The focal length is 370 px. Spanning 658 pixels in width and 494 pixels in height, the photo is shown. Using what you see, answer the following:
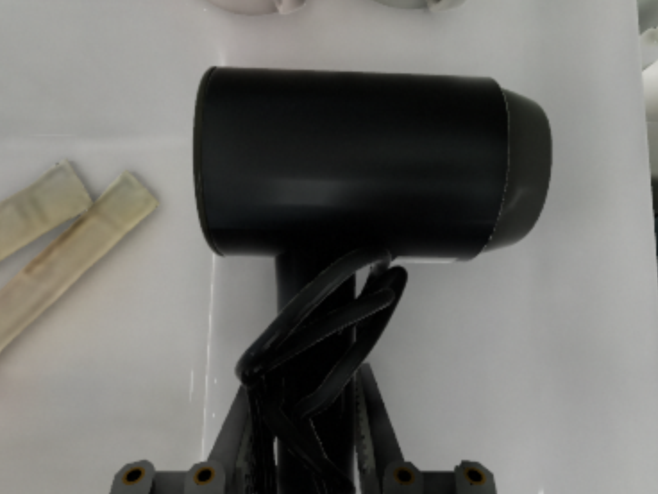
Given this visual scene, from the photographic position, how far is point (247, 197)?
0.392ft

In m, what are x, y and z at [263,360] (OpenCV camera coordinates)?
(-0.020, 0.035, 0.111)

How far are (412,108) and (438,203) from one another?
3.1cm

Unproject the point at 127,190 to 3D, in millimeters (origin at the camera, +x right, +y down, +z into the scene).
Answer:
(-177, -48, 323)

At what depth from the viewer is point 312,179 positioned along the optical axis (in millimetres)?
119

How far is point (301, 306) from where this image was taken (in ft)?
0.363

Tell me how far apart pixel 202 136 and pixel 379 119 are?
0.056 meters

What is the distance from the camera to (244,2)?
0.682ft

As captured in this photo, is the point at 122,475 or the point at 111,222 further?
the point at 111,222

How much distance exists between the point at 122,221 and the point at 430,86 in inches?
11.29

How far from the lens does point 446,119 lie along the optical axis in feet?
0.397

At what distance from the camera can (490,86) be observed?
12.8cm

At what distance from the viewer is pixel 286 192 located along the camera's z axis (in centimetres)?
11.9

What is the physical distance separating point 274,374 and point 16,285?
0.988 ft

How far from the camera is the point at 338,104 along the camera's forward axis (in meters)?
0.121
